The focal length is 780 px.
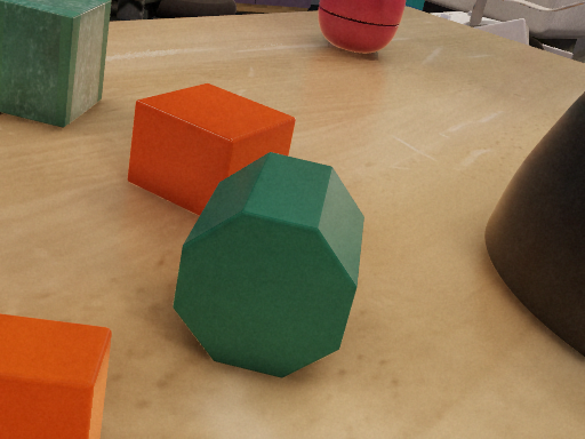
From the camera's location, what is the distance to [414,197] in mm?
282

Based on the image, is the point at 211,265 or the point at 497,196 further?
the point at 497,196

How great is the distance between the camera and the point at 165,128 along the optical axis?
0.756 ft

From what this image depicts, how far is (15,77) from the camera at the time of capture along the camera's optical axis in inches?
10.52

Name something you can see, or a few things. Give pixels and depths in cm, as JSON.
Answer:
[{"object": "green block", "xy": [255, 308], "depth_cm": 16.4}]

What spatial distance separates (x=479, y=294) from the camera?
22.5 cm

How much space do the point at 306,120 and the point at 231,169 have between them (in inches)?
4.63

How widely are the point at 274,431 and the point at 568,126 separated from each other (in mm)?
138

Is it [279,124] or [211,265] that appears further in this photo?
[279,124]

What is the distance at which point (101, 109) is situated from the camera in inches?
11.77

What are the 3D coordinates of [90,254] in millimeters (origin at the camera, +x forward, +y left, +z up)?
(202, 52, -9)

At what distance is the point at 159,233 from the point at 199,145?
2.8cm

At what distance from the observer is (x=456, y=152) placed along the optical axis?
1.110 feet

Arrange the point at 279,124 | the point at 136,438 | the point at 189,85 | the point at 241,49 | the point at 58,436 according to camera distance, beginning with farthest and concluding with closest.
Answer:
1. the point at 241,49
2. the point at 189,85
3. the point at 279,124
4. the point at 136,438
5. the point at 58,436

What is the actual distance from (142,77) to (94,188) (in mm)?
121

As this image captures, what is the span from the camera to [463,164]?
12.85 inches

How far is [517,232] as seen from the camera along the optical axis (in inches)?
9.15

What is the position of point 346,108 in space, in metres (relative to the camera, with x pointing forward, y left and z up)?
(0.365, -0.025, 0.052)
